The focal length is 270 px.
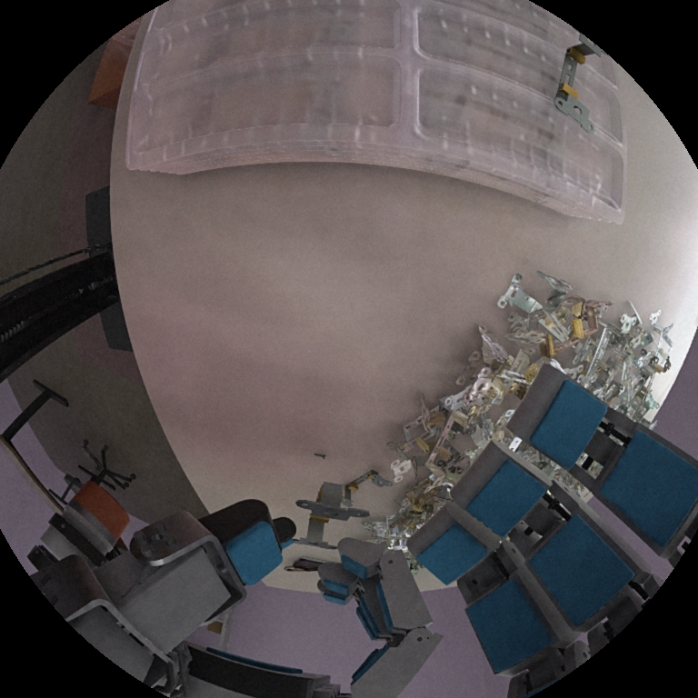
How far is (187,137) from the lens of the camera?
10.1 cm

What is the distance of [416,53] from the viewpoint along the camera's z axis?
0.241 ft

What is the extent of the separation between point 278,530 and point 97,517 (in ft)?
0.714

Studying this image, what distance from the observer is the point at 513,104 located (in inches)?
3.45

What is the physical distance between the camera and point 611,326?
0.601 feet

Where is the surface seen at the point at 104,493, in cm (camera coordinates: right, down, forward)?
(-25.7, 15.1, 17.2)

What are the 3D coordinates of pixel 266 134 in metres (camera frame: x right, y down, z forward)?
(-0.040, -0.105, 0.098)

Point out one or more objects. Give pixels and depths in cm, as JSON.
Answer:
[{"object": "yoke", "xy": [500, 371], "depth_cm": 20.0}, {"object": "bracket", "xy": [325, 499], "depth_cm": 12.0}]

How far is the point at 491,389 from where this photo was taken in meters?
0.238

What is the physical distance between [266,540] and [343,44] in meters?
0.228

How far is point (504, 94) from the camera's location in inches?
3.28

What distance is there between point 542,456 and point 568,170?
0.304 metres

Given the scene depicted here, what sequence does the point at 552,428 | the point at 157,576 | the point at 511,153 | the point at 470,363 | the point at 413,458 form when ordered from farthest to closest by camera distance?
1. the point at 413,458
2. the point at 470,363
3. the point at 511,153
4. the point at 552,428
5. the point at 157,576

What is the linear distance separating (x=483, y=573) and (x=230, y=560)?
0.302 feet

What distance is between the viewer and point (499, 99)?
88 mm

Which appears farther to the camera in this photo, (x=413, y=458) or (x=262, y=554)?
(x=413, y=458)

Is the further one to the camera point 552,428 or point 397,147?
point 397,147

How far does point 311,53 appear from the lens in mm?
75
